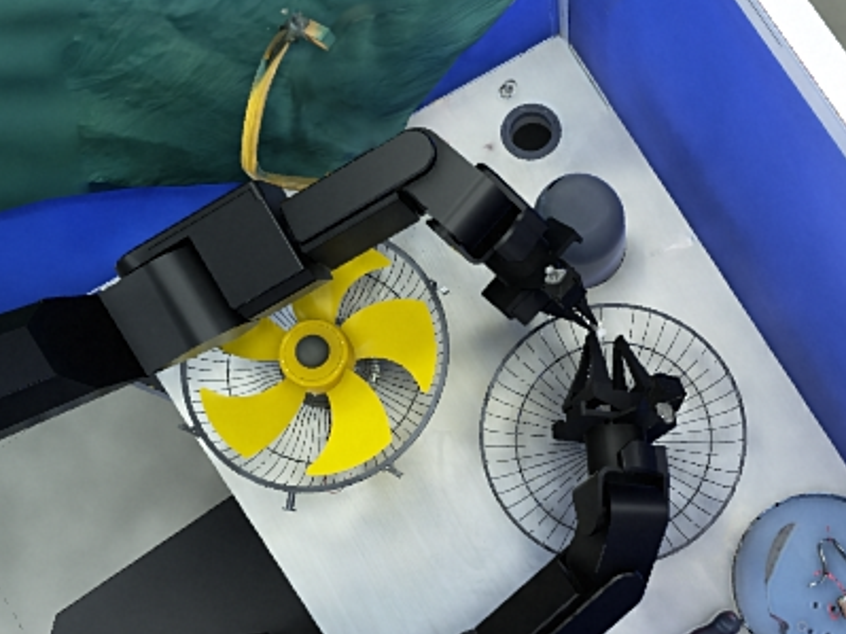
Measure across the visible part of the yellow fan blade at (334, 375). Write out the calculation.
Actual span ~ 25.4 cm
Edges: (229, 445), (430, 312)
Span in pixels = sqrt((430 - 229)**2 + (445 - 312)**2) = 241 px
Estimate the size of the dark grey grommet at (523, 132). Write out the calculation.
Actual span ~ 7.6 cm
Edges: (500, 132), (561, 132)
Span in pixels = 561 - 500 = 61 px
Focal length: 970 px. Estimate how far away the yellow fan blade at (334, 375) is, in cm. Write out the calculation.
Distance from the camera = focal length * actual span / span in pixels = 970 * 25.4 / 241 = 102.2 cm
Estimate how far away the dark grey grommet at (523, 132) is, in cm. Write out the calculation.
Distance from the camera = focal length * actual span / span in pixels = 970 * 7.6 / 61 = 120.9 cm
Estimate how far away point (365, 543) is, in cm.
112.6
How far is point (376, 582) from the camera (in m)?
1.12
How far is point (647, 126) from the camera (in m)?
1.12
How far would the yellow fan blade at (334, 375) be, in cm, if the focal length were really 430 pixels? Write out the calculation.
Distance from the camera = focal length * actual span / span in pixels = 430 * 25.4 / 241 = 45.3 cm
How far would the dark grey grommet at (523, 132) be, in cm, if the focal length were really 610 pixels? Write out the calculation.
Distance from the camera = focal length * actual span / span in pixels = 610 * 7.6 / 61 = 76.0 cm
